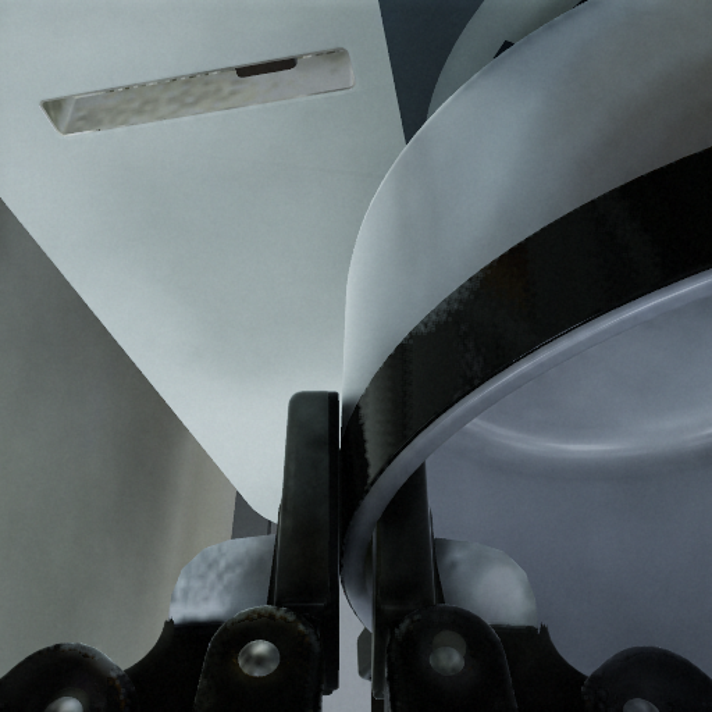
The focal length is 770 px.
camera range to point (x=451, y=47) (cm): 14.2
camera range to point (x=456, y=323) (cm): 8.2
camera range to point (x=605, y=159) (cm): 7.9
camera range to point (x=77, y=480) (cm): 51.8
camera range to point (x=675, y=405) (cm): 17.2
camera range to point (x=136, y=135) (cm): 16.0
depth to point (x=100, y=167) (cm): 16.7
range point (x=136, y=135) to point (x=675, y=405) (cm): 13.0
